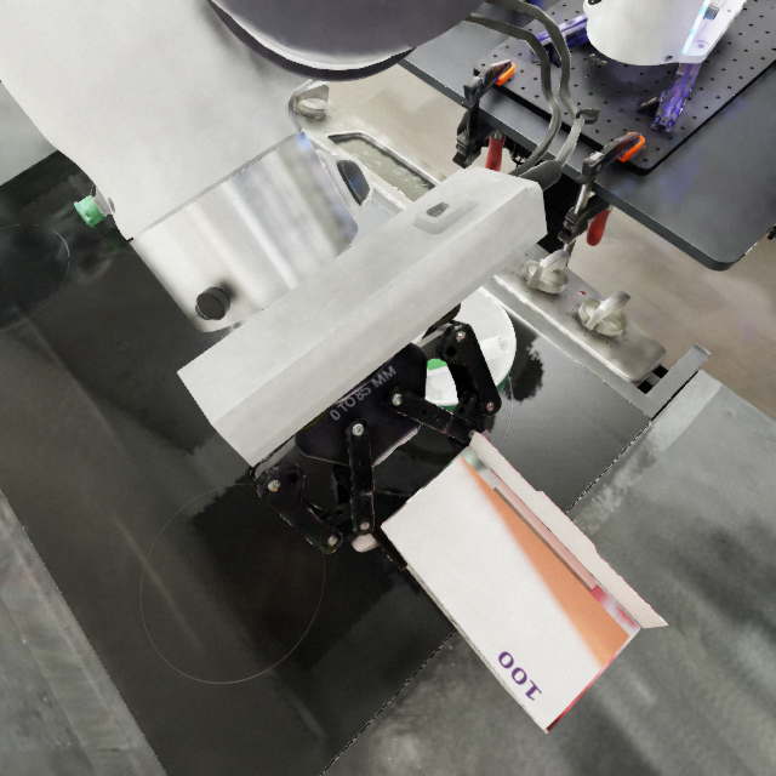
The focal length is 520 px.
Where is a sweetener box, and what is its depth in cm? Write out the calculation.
Position in the image: (561, 648)
Edge pixels: (459, 632), (575, 525)
Span in pixels = √((575 - 459)² + (632 - 525)²) = 158 px
True span ≈ 7.8 cm
Distance = focal length × true span / span in pixels = 520 × 7.8 / 158 = 25.7 cm
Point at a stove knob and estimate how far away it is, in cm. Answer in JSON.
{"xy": [603, 320], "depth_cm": 54.0}
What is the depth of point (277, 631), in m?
0.449
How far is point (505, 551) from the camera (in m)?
0.268
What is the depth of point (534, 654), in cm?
24.9
